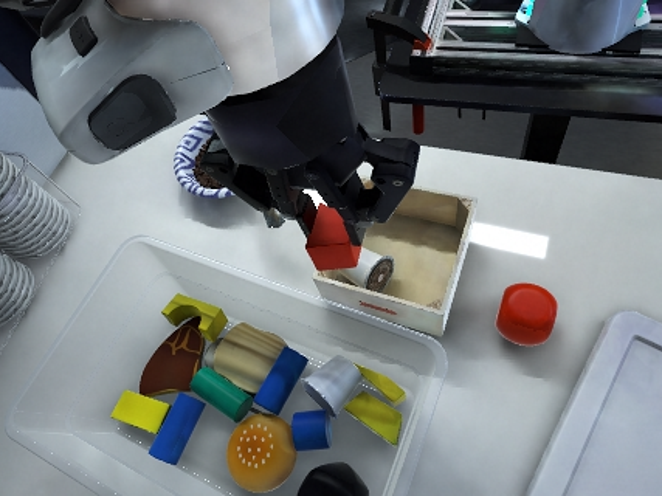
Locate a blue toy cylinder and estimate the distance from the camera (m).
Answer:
(186, 406), 0.446 m

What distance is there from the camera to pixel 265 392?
17.26 inches

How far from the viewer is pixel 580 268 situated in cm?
47.4

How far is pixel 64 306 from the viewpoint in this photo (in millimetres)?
569

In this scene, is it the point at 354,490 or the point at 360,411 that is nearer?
the point at 354,490

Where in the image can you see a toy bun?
[276,456]

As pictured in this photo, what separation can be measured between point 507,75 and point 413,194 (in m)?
0.376

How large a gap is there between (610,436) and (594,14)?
55.6cm

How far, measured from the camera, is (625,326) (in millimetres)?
425

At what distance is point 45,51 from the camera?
0.180m

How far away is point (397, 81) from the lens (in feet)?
2.570

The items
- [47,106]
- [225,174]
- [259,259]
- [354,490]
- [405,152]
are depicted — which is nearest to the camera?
[47,106]

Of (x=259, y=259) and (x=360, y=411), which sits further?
(x=259, y=259)

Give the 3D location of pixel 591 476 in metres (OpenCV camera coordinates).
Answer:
(0.215, 0.189, 0.379)

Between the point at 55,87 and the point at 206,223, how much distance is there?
0.428 metres

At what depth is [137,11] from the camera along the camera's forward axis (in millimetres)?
150

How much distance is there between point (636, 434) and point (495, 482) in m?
0.124

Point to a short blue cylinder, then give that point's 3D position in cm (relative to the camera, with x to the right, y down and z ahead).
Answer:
(315,423), at (-1.4, 15.8, 41.2)

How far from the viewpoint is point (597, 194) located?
1.673 ft

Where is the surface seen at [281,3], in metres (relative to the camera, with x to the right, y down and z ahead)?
(-0.017, -0.082, 0.153)
